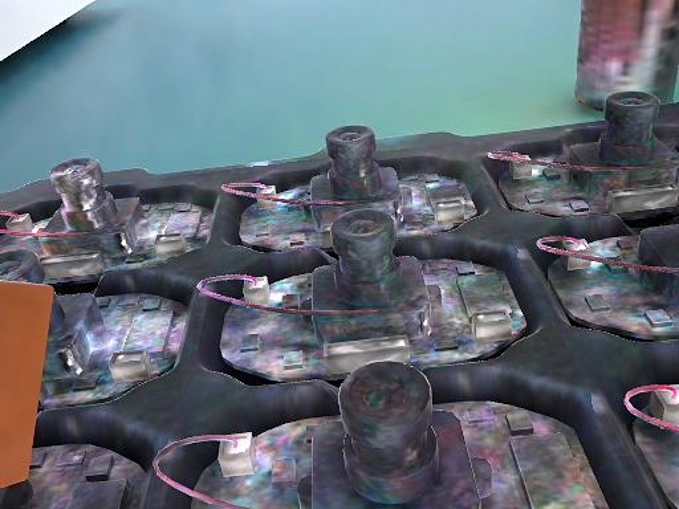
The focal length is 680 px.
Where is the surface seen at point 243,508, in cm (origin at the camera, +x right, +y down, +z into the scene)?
(-1.4, 3.8, 10.2)

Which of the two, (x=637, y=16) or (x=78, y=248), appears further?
(x=637, y=16)

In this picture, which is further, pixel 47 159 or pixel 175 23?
pixel 175 23

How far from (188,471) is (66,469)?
0.024 metres

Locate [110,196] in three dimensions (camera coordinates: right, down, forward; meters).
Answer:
(-0.066, -0.017, 0.198)

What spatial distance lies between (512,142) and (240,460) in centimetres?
14.4

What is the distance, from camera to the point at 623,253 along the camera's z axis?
16.6 cm

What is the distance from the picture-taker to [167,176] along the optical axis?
228mm

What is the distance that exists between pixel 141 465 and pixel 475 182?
122 millimetres

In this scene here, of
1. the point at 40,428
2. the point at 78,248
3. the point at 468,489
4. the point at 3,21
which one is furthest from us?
the point at 3,21

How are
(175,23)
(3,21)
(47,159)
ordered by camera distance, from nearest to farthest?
1. (47,159)
2. (3,21)
3. (175,23)

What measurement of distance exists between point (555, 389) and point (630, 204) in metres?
0.077

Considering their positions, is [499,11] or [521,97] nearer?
[521,97]

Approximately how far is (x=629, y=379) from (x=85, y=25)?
626 mm

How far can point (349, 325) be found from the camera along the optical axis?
0.145 meters

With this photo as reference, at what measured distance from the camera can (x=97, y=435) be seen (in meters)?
0.135

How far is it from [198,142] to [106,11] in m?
0.422

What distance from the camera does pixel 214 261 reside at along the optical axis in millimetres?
178

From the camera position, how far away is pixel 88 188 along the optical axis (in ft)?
0.620

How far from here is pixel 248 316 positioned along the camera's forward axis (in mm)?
162

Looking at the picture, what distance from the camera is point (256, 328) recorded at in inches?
6.22

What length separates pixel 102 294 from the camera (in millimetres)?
178

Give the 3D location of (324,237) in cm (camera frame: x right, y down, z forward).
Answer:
(-0.4, -0.4, 18.3)
